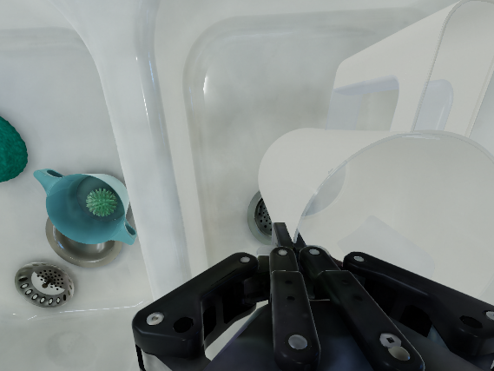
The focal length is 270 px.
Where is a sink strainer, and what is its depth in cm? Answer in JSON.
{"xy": [24, 289], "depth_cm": 44.1}
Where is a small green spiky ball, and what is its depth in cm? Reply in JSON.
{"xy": [101, 204], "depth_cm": 37.0}
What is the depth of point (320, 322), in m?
0.09
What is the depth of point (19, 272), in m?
0.42
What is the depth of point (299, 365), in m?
0.07
